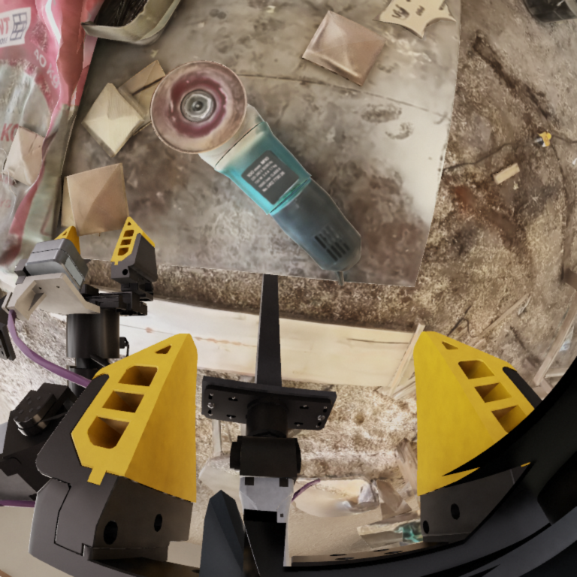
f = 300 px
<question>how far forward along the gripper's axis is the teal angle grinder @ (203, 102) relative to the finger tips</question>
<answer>0.197 meters</answer>
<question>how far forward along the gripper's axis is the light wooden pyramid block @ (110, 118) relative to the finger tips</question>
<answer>0.264 meters</answer>
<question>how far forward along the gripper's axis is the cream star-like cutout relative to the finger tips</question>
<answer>0.343 meters</answer>
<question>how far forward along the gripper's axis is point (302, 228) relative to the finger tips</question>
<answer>0.191 meters</answer>
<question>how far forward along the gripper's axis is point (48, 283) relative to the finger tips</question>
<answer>0.062 meters</answer>
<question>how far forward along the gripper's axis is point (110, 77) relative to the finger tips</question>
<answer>0.301 meters</answer>
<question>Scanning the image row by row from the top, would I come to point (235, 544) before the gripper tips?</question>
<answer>no</answer>
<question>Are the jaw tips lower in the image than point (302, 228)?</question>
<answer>yes</answer>
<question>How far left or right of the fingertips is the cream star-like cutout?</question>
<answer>0.169 meters right</answer>
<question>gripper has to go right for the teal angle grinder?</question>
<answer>no</answer>
